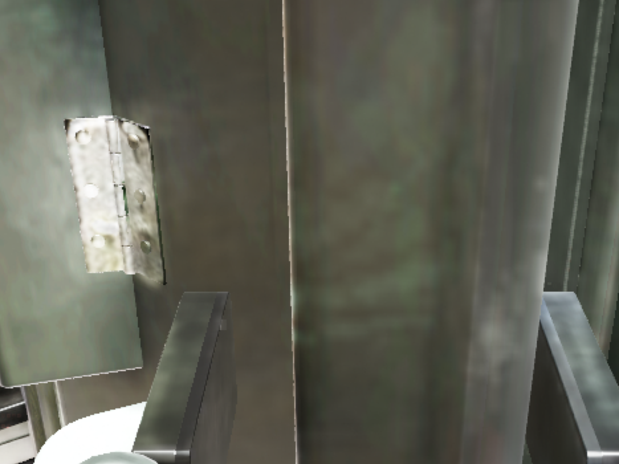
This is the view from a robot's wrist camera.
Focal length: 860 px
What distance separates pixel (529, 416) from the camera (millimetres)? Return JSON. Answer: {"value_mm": 128}
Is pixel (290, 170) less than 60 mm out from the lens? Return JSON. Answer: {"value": false}
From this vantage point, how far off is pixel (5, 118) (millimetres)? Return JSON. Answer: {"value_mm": 203}
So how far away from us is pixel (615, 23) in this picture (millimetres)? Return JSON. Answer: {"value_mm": 233}
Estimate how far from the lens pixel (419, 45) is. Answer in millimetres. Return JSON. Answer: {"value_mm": 80}
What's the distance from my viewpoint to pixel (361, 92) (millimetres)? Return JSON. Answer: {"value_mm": 86}
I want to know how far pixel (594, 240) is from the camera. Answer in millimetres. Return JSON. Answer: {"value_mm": 260}
